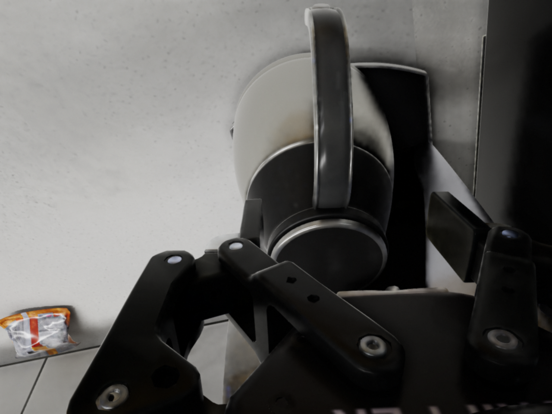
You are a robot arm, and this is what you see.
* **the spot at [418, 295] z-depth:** 10 centimeters
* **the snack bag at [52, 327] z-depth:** 62 centimeters
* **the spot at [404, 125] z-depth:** 40 centimeters
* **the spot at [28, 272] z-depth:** 57 centimeters
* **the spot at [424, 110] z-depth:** 39 centimeters
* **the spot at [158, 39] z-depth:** 35 centimeters
